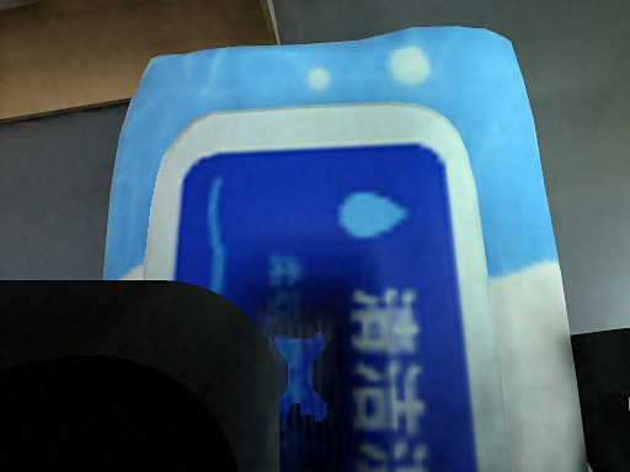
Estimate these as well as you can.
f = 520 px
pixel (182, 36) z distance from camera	192 mm
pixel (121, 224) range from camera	108 mm
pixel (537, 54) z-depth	191 mm
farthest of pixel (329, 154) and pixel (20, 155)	pixel (20, 155)
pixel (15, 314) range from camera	23 mm
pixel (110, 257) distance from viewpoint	106 mm
